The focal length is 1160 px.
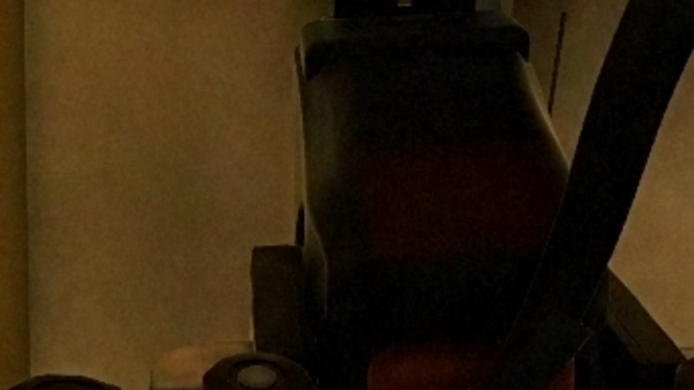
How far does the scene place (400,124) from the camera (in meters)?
0.144

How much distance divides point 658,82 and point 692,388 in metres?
0.035

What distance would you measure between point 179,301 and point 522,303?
134 mm

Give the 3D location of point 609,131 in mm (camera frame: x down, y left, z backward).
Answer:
(-6, -24, -108)

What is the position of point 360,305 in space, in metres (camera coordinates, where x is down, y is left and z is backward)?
(0.011, -0.001, -0.120)

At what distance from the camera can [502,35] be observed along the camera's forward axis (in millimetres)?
164

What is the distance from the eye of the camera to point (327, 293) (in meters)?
0.125

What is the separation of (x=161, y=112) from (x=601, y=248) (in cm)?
13.1

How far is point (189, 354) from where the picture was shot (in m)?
0.135

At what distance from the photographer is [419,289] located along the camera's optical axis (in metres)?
0.118

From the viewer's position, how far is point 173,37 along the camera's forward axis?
0.726ft

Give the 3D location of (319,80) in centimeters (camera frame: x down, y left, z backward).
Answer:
(-1.6, 0.4, -16.1)

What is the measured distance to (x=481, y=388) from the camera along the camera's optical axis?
118mm

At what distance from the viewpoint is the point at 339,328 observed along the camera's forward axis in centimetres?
12.4

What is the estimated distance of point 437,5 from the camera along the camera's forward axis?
173 millimetres
